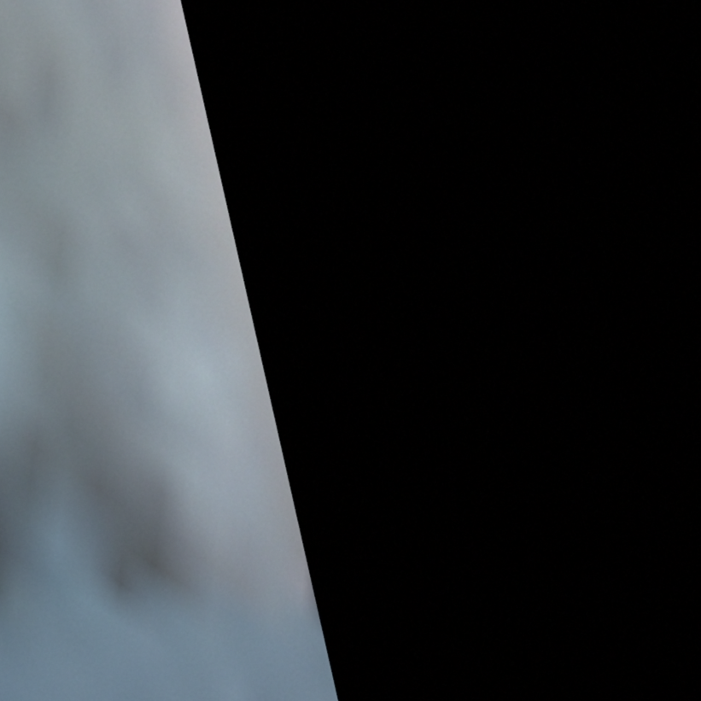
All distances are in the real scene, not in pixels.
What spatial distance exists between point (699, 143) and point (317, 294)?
0.529 m

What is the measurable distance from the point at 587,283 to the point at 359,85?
38.1 centimetres

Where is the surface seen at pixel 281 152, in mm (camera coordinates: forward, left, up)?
(1153, 87, 251)

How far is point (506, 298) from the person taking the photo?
119.6 centimetres

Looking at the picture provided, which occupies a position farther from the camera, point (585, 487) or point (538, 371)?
point (585, 487)

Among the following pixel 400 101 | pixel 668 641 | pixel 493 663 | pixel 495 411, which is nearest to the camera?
pixel 400 101

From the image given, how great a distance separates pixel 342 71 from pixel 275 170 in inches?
6.35

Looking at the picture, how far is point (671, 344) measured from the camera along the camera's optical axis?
3.869 feet

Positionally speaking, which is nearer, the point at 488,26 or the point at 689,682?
the point at 488,26

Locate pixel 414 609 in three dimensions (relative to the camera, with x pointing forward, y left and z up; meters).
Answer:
(1.577, -0.112, -0.452)

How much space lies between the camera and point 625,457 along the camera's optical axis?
1297 mm

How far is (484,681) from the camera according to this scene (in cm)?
164.5

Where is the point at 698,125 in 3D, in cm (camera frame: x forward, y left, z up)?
(101.8, -39.6, 25.6)

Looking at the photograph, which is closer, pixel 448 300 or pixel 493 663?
pixel 448 300

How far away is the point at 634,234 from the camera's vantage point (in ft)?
3.631

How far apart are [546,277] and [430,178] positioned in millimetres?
200

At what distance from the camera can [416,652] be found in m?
1.642

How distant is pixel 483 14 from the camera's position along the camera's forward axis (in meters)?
1.005

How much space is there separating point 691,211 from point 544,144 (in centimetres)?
19.5

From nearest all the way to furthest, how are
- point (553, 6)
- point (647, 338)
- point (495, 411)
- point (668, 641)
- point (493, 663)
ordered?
1. point (553, 6)
2. point (647, 338)
3. point (495, 411)
4. point (668, 641)
5. point (493, 663)

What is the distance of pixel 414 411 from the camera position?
1.336 metres

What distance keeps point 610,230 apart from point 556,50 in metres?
0.232

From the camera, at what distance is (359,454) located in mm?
1406
